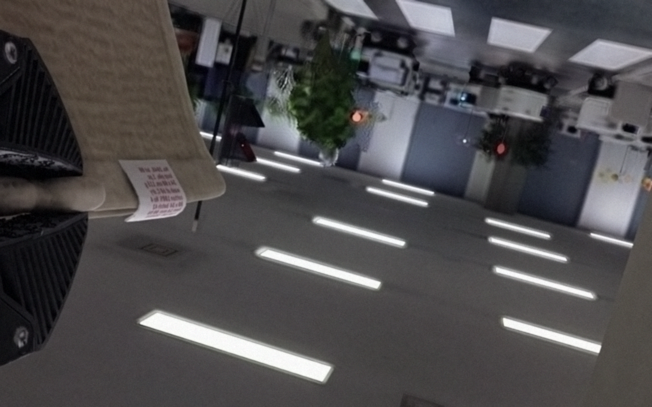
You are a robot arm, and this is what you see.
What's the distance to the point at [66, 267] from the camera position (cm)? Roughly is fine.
18 cm.

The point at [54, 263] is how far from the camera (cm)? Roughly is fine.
17 cm.

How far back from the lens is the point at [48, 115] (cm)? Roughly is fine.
17 cm.

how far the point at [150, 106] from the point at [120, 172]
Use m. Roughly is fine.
0.04 m.

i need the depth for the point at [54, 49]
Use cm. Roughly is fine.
23 cm.

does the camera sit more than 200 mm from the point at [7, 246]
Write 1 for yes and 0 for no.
0

